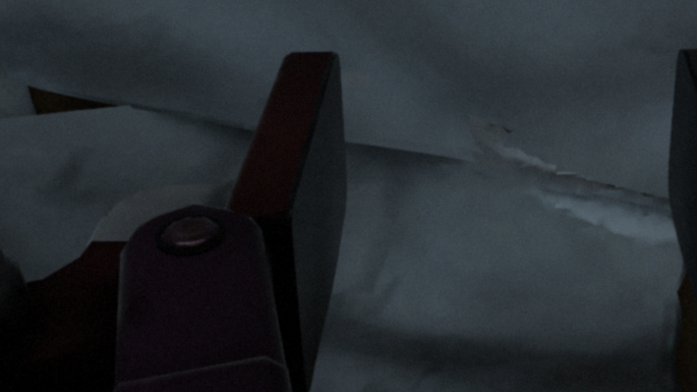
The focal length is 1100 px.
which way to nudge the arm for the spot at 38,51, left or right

Compared with the jaws, the spot at 38,51 is off to the left.

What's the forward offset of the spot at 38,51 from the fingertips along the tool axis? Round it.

Counting only the direction the gripper points, the spot at 38,51 is ahead of the jaw tips by 3 in.

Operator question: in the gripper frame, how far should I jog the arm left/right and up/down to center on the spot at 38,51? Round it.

Aligning the claw with the spot at 38,51 in the gripper frame takes 4 in to the left and 1 in down.

